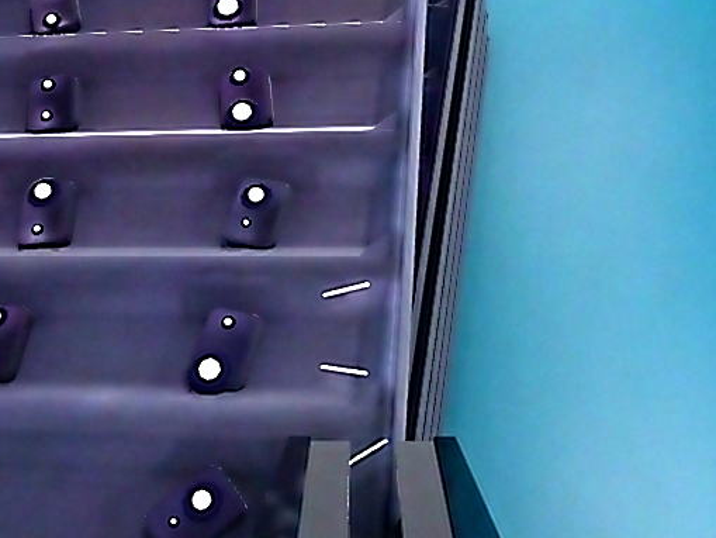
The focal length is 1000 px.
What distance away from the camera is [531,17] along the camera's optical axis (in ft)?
1.570

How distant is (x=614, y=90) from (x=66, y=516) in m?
0.325

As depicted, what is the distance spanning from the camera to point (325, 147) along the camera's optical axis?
243mm

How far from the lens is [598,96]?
0.451 meters

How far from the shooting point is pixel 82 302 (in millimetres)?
235

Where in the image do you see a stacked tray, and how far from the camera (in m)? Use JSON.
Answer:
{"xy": [481, 13], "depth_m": 0.424}

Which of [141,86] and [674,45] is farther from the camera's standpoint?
[674,45]

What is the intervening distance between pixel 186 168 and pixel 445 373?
0.159 m

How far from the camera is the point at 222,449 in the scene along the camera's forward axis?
8.31 inches

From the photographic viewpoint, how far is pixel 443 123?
357 millimetres

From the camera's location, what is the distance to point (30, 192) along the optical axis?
0.252 m

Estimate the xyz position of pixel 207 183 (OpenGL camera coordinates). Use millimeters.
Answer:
(-38, 21, -249)

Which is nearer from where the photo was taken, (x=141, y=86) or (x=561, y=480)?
(x=141, y=86)

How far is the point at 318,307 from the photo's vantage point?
0.744 feet

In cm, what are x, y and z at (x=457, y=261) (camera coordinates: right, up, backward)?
(3.9, 0.3, -39.2)

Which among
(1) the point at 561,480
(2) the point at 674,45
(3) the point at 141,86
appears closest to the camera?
(3) the point at 141,86

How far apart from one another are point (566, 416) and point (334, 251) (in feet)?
0.578

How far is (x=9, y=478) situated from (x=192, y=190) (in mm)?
79
